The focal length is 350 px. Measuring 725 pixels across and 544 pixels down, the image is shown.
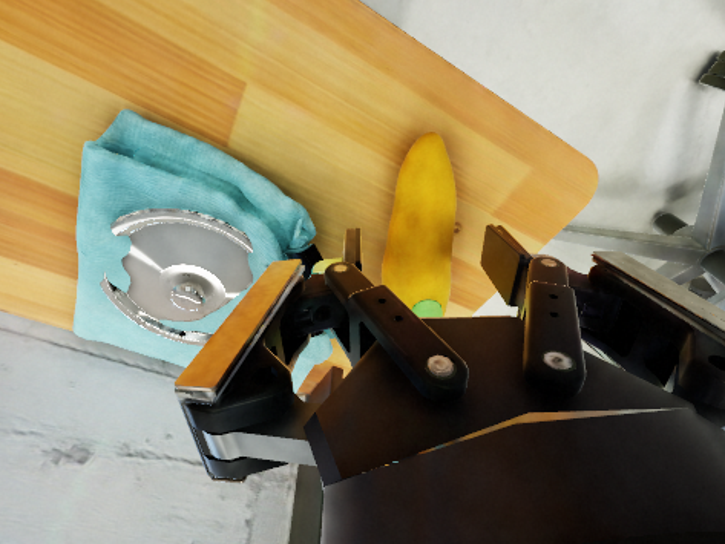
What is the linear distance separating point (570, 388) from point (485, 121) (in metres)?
0.12

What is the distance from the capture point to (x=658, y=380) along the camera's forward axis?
0.338ft

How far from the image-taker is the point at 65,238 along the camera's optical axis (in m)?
0.19

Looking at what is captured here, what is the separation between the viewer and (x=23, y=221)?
18.3 cm

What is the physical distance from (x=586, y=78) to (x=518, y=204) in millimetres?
676

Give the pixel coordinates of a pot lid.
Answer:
(177,275)

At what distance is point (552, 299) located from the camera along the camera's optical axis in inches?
3.85

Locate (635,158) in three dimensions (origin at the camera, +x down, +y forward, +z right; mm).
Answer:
(-246, 768, 587)

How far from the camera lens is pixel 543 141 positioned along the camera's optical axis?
16.4 cm

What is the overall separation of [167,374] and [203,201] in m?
0.15

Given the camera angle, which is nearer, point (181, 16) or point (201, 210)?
point (181, 16)

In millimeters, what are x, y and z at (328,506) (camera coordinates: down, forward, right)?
(40, 61, -6)

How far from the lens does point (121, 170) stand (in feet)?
0.48

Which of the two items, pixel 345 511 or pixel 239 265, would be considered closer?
pixel 345 511

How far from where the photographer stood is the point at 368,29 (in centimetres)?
13.5

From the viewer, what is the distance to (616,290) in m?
0.11

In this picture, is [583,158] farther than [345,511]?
Yes

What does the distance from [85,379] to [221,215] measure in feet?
0.49
